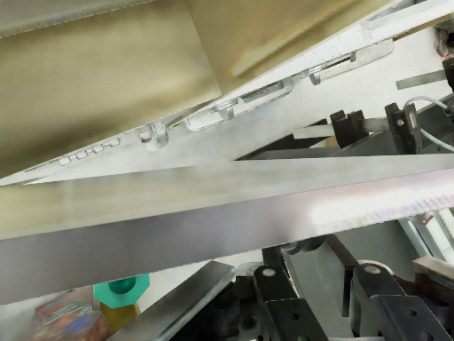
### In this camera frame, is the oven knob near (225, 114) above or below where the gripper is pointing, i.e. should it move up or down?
up

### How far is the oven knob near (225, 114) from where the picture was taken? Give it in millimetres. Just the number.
554

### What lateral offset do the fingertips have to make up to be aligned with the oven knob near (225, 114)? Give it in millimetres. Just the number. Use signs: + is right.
-37

